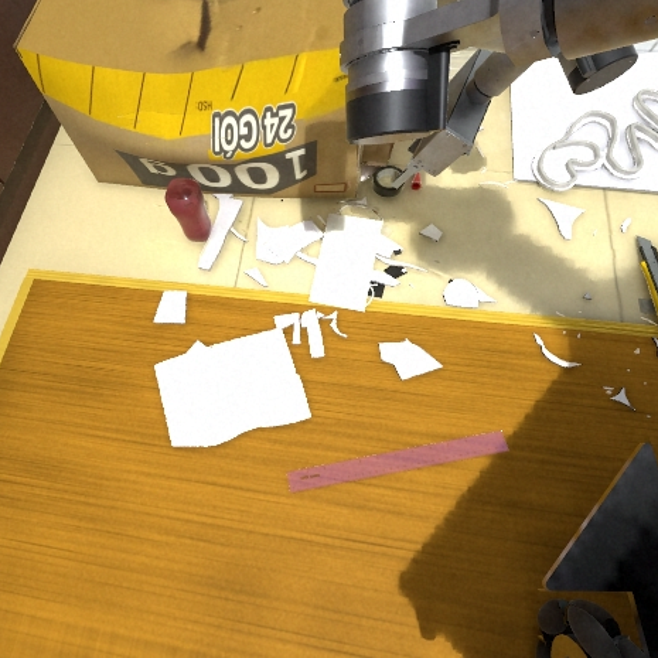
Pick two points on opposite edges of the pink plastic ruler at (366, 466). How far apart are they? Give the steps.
Actual size ≈ 30.9 cm
Edges: (288, 482), (505, 440)
Apparent size = sqrt((505 - 288)^2 + (482 - 440)^2) = 221 px
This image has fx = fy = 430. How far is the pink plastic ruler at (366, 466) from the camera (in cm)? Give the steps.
Depth = focal length * actual size / apparent size = 430 * 30.9 / 221 = 60.1 cm
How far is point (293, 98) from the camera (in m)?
0.580
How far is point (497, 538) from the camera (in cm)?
56.2
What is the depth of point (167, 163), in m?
0.706
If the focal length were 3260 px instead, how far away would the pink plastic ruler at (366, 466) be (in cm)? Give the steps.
Depth = focal length * actual size / apparent size = 3260 * 30.9 / 221 = 455.8 cm
